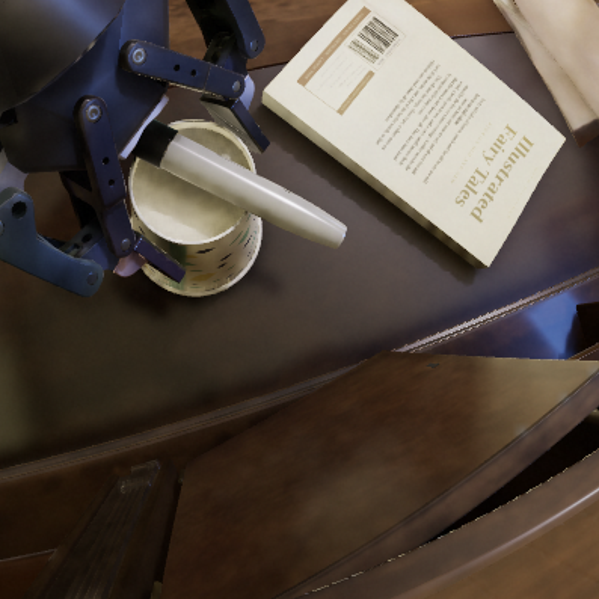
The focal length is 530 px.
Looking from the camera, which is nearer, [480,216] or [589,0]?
[480,216]

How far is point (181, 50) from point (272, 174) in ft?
0.389

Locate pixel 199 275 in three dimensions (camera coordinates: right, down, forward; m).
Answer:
(-0.055, -0.013, 0.292)

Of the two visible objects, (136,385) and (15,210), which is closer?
(15,210)

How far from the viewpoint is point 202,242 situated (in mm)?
232

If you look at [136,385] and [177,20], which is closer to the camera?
[136,385]

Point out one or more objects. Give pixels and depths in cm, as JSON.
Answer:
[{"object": "beige paper", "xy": [563, 43], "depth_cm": 40.1}, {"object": "marker pen", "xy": [294, 221], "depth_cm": 22.6}]

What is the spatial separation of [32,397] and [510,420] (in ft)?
0.985

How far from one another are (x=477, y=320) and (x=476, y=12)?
10.55 inches

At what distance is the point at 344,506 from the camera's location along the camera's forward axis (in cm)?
15.1

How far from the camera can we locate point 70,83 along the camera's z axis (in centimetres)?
15.6

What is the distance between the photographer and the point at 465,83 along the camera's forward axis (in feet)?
1.166

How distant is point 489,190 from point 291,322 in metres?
0.168

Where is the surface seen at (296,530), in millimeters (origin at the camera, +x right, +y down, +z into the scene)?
(-3, 70, 152)

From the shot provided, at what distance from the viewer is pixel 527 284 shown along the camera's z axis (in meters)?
0.382

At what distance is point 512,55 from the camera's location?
395mm

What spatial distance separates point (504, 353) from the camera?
371 mm

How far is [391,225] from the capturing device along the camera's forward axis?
0.368 metres
